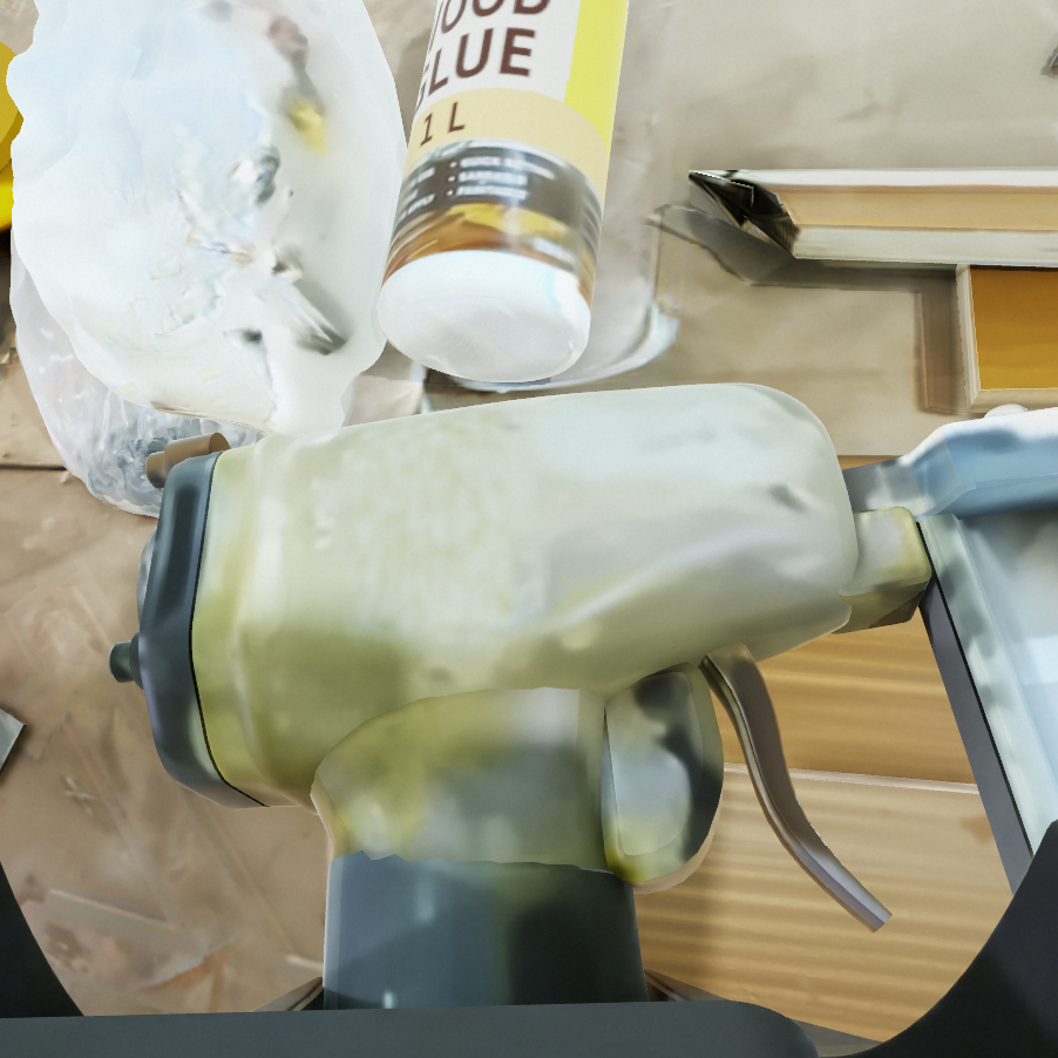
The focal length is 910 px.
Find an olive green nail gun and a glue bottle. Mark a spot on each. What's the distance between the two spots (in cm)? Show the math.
Olive green nail gun: pixel (435, 597), depth ≈ 14.0 cm
Glue bottle: pixel (485, 190), depth ≈ 30.1 cm
Difference in the image plane ≈ 11.8 cm
Depth difference = 30.1 - 14.0 = 16.1 cm
Straight-line distance = √(difference in the image plane² + depth difference²) = √(11.8² + 16.1²) = 20.0 cm
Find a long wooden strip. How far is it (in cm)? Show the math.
Pixel: (1030, 217)
Edges: (949, 167), (949, 263)
Size in the image = 263 - 167 = 96 px
Real size ≈ 3.1 cm
Depth = focal length × real size / size in the image = 910 × 3.1 / 96 = 29.4 cm
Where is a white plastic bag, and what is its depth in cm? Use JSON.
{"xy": [234, 19], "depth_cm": 25.8}
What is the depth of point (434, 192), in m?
0.31
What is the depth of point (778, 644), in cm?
15.0
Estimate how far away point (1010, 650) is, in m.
0.14
